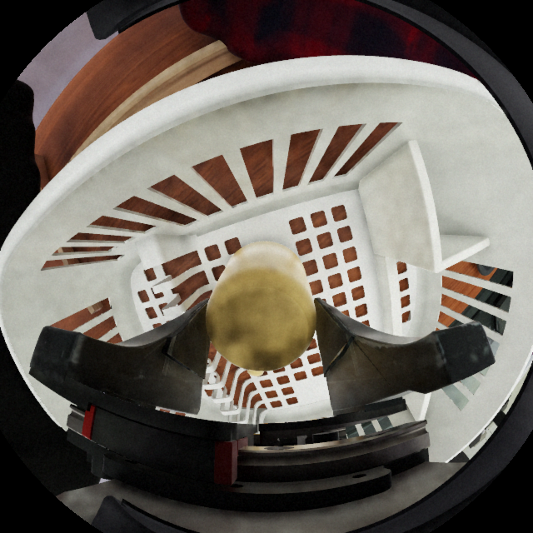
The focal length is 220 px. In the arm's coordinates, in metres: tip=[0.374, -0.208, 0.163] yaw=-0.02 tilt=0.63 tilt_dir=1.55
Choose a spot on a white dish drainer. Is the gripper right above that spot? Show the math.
White dish drainer: at (462, 170)
Going straight down, the gripper lands at: (264, 271)
Error right in the picture: about 0.150 m
Error up in the picture: about 0.091 m
Picture right, in the arm's axes = (cos(yaw), sin(yaw)) = (cos(-0.02), sin(-0.02)) = (1.000, -0.020)
Picture up, in the arm's axes = (-sin(yaw), cos(yaw)) = (0.020, 1.000)
Move = error right * picture right + error up * picture up = 0.150 * (1.000, -0.020) + 0.091 * (0.020, 1.000) = (0.152, 0.088) m
Goal = tip + move = (0.374, -0.208) + (0.152, 0.088) = (0.526, -0.120) m
Distance to move = sqrt(0.152^2 + 0.088^2) = 0.176 m
Lined up (within 0.02 m)? 0.176 >= 0.02, so no
